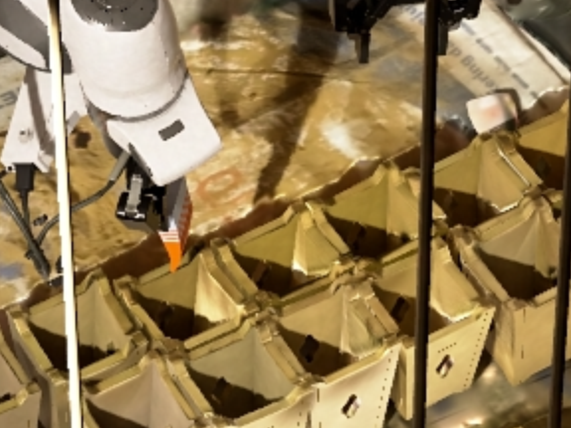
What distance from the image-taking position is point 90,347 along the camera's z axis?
4495mm

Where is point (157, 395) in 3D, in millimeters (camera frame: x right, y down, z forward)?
(-111, 157, 4397)

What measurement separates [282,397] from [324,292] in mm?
104

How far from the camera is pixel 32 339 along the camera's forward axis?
440.6cm

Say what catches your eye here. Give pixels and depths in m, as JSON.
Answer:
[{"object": "tan container", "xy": [381, 240], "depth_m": 4.577}]

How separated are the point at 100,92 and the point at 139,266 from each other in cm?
52.2

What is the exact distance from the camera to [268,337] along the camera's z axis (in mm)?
4402

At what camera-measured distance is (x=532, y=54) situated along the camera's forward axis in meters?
4.759

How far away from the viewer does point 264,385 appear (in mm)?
4432

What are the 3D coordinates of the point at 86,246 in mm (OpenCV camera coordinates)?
(-181, 30, 4617)

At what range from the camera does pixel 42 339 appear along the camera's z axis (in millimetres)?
4453

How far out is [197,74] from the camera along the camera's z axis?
15.594 feet

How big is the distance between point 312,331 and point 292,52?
0.405m

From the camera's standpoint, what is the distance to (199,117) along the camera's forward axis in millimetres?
4135
